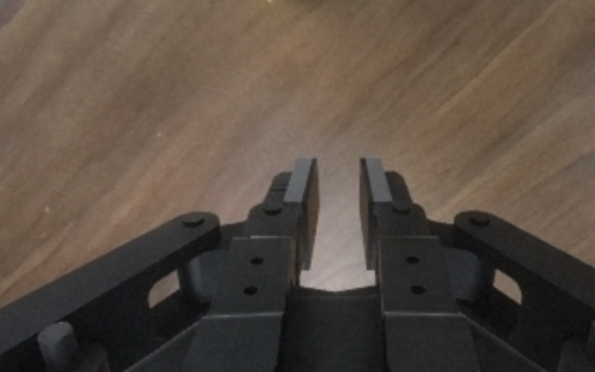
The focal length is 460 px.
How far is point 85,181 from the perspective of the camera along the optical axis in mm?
449

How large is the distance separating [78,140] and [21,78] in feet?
0.227

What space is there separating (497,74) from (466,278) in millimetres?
309

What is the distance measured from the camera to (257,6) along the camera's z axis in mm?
379

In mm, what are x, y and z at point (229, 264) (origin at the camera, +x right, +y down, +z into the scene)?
(-12, 14, 87)

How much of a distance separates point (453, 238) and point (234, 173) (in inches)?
12.98

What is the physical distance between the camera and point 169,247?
0.103 meters

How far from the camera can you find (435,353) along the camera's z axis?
5.9 centimetres

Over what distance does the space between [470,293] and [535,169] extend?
321 mm

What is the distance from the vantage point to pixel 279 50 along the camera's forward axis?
387 millimetres

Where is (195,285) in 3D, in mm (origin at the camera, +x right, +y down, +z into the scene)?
(-24, 23, 114)

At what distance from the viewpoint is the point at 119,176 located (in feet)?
1.450

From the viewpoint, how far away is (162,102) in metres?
0.415

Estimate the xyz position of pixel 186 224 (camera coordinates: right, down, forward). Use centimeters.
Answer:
(-2.5, 0.9, 11.1)

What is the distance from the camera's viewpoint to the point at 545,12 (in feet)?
1.126

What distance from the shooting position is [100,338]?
0.300ft

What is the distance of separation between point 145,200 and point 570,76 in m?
0.392
